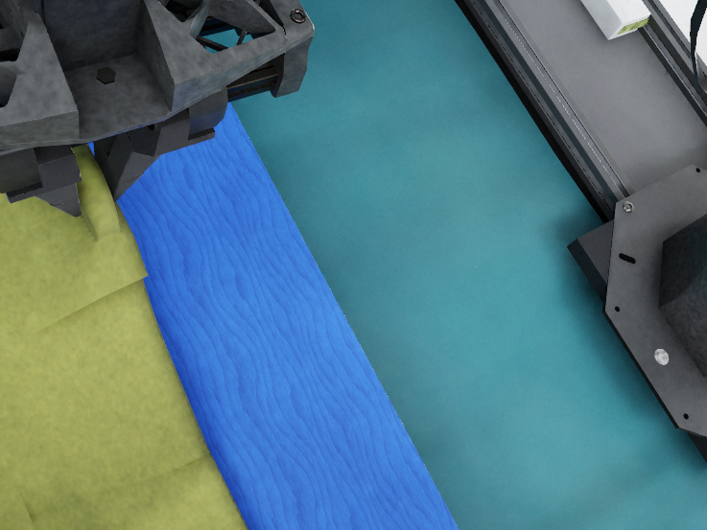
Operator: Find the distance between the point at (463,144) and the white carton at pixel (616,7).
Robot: Roughly 19.7 centimetres.
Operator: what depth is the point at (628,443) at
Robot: 51.2 centimetres, roughly.
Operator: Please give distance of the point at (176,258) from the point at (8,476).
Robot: Just about 12.2 centimetres.
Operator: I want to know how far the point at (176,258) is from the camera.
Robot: 39.9 centimetres, roughly.
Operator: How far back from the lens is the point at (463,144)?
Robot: The depth is 56.8 centimetres.
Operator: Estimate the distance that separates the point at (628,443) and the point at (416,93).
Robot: My estimate is 28.0 centimetres.
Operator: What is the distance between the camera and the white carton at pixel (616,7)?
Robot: 64.1 centimetres, roughly.
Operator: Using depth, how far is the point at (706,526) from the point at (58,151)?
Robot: Somewhere around 45.1 centimetres.
